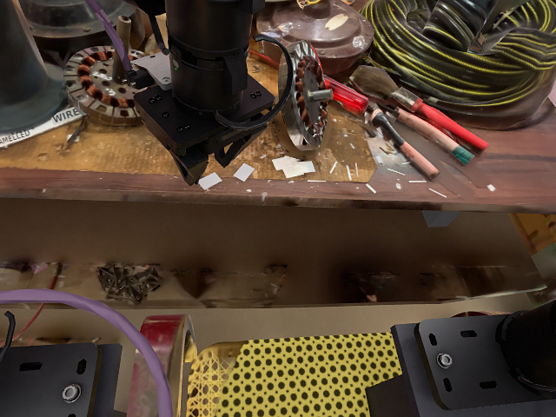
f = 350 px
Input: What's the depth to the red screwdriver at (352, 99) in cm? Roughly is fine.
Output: Estimated at 51 cm.
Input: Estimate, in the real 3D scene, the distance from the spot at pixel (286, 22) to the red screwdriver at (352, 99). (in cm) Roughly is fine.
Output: Estimated: 16 cm.
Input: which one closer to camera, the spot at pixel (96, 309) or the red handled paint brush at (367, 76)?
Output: The spot at pixel (96, 309) is the nearer one.
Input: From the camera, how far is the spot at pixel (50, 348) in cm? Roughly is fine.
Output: 26 cm.
